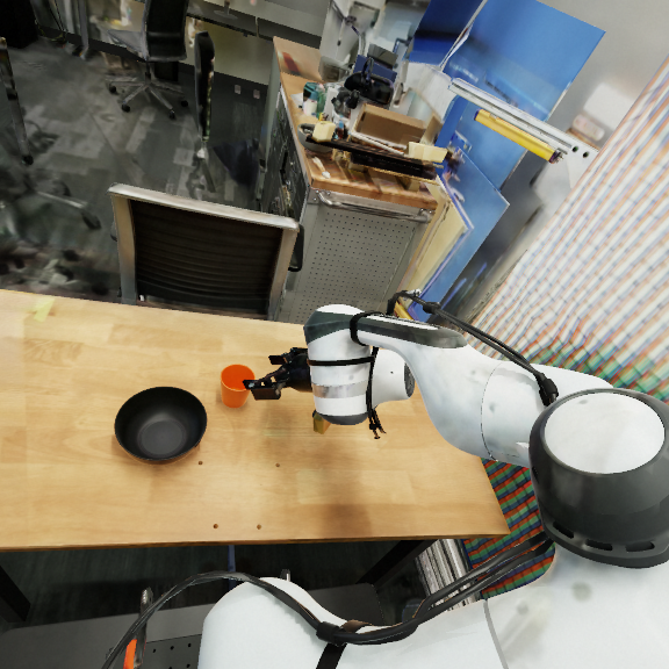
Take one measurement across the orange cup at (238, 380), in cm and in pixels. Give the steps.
Real span ≈ 10.0 cm
Endpoints: (238, 363), (238, 407)
Span in pixels = 407 - 363 = 44 px
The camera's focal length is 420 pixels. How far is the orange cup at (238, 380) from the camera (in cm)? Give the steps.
Depth = focal length * real span / span in pixels = 420 * 10.0 / 44 = 95.5 cm
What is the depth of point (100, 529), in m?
0.722
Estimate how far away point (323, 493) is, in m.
0.880
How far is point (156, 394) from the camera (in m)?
0.881
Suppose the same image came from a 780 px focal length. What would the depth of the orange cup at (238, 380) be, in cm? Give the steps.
Depth = focal length * real span / span in pixels = 780 * 10.0 / 44 = 177.3 cm
